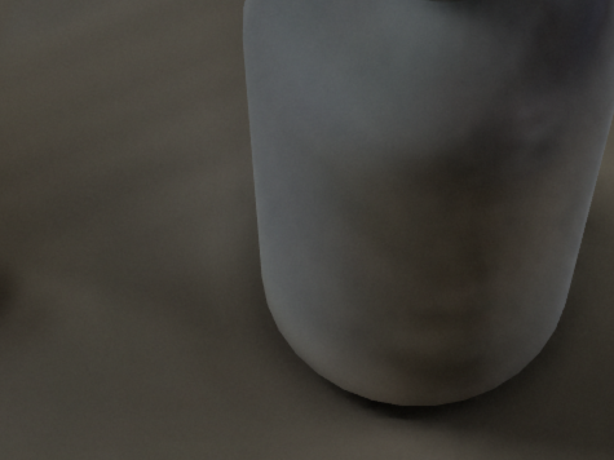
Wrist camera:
Is it the case that pixel 225,63 is closer to the camera than the white plastic bottle at 422,7? Write 1 for yes and 0 for no.
=> 0
what is distance of pixel 606,416 to the camera
Give it in metres. Leave out the unit.
=> 0.241
Can you tell me which is farther away, pixel 82,177 or pixel 560,142?
=> pixel 82,177
Depth reading at pixel 4,273? Give it in metres. Leave out the unit.
=> 0.252
Tell me the distance from the viewpoint to pixel 526,82. Give it in metres. Leave out the unit.
=> 0.182
Measure the straight-line distance from the white plastic bottle at 422,7 to pixel 225,63. Give it in metres. Leave out the unit.
=> 0.089
